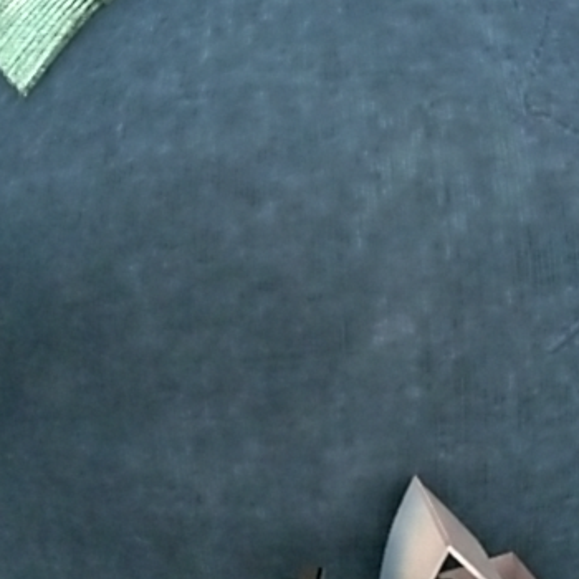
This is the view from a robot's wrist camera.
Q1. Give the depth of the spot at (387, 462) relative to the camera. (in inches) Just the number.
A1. 6.1

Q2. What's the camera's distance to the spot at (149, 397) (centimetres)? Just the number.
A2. 17.1

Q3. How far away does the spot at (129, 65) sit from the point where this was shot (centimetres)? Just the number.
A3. 18.9

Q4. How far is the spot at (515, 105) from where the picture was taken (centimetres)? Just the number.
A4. 15.9

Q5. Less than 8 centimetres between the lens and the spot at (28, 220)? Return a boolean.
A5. False

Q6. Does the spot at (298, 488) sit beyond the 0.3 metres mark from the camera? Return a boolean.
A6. False

